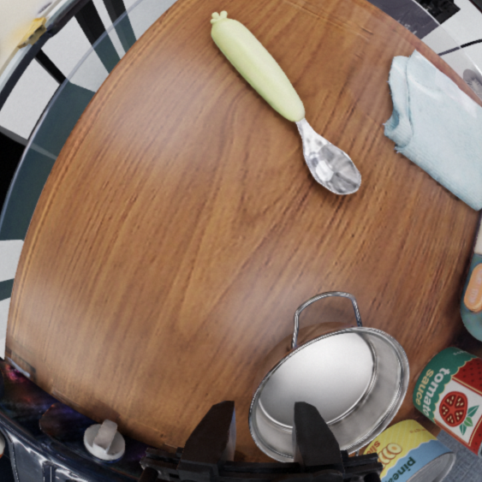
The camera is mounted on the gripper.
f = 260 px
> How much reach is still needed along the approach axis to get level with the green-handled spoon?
12 mm
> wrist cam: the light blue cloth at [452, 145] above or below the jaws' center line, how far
up: 171 mm
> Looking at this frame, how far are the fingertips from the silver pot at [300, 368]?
40 mm
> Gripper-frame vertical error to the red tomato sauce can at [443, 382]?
down: 11 mm
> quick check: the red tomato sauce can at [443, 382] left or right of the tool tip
right
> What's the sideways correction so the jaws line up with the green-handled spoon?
right: 9 mm
